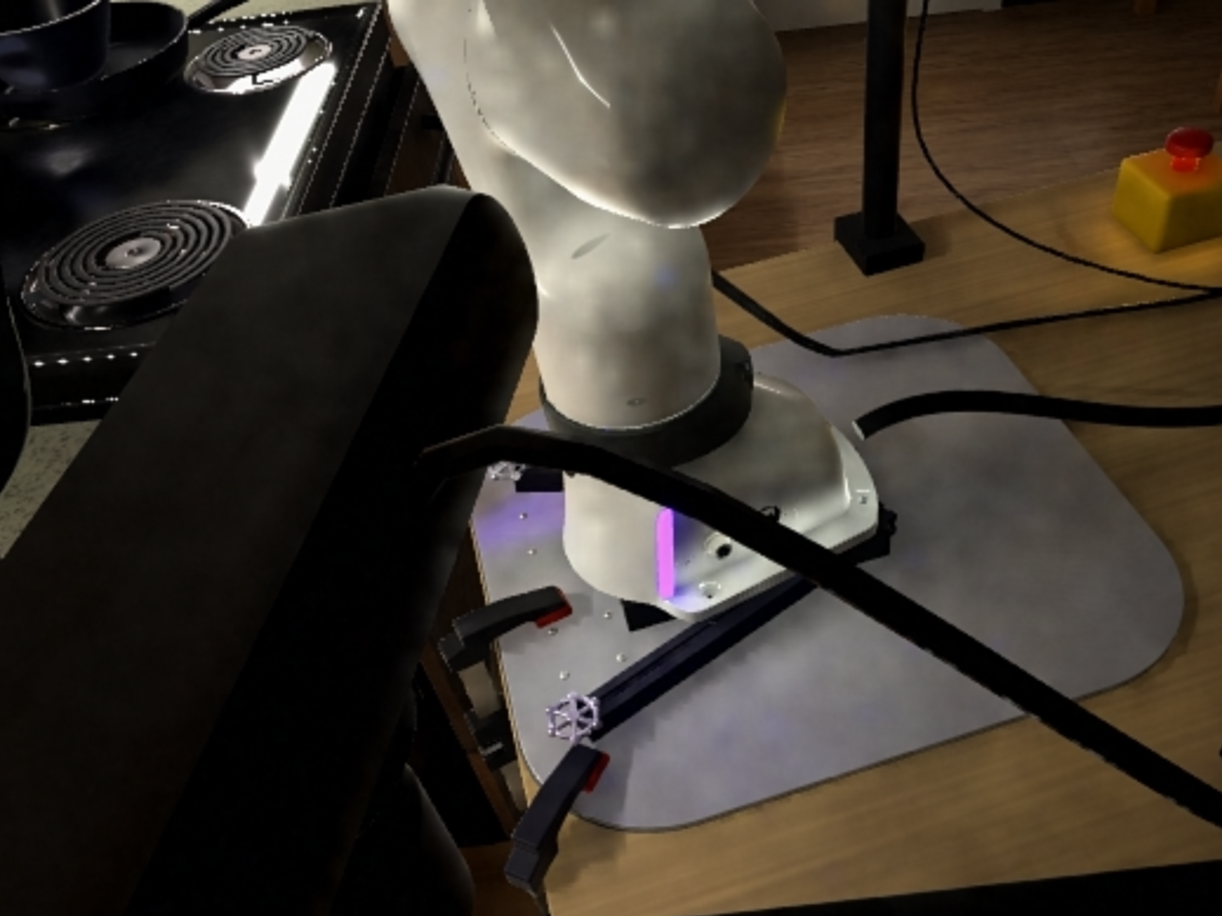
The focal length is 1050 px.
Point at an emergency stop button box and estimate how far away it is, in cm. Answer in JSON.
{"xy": [1171, 182], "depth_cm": 93.5}
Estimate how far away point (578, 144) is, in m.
0.43
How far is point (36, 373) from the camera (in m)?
0.89
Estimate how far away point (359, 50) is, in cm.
127.5
